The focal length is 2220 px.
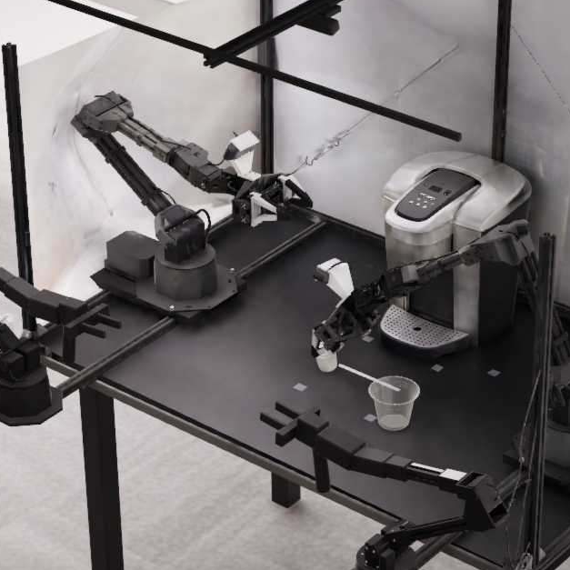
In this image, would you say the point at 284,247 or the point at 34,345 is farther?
the point at 284,247

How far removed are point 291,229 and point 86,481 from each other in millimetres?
706

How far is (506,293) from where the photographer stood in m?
4.389

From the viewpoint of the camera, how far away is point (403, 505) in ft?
12.958

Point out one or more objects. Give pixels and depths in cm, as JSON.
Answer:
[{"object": "perforated drip tray", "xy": [403, 324], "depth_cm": 440.6}, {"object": "clear plastic cup", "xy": [386, 399], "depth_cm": 418.0}]

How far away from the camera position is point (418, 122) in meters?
3.338

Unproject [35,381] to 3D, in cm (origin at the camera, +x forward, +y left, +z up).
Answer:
(412.5, 46.4, -17.9)

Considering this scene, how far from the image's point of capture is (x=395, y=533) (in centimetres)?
361.4

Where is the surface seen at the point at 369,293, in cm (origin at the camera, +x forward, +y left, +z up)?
(415.8, -15.8, -1.5)

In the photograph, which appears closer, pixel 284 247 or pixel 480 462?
pixel 480 462

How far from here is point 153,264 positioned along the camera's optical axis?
4547 mm

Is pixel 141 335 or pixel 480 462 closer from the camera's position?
pixel 480 462

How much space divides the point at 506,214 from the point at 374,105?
37.05 inches

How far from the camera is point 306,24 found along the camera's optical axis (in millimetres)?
3766

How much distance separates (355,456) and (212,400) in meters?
0.696

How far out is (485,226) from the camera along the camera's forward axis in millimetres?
4236

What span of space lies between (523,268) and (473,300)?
440mm

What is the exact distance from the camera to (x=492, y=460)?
13.328 ft
